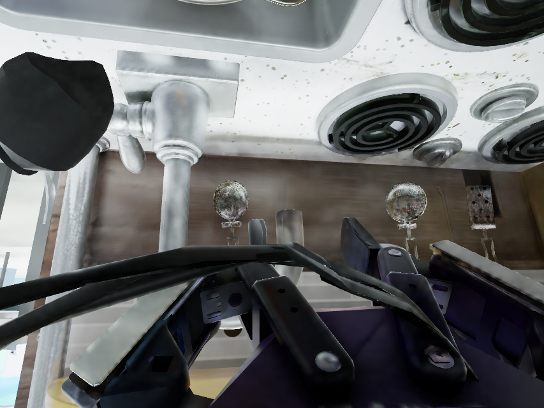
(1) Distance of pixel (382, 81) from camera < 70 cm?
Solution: Yep.
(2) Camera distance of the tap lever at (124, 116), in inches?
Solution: Estimated at 9 in.
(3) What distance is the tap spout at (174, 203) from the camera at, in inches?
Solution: 9 in from the camera.
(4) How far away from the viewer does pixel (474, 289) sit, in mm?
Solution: Around 111 mm.
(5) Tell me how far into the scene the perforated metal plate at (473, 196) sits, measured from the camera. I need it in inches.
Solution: It's 15 in away.
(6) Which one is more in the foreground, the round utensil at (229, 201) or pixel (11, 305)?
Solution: Going with pixel (11, 305).
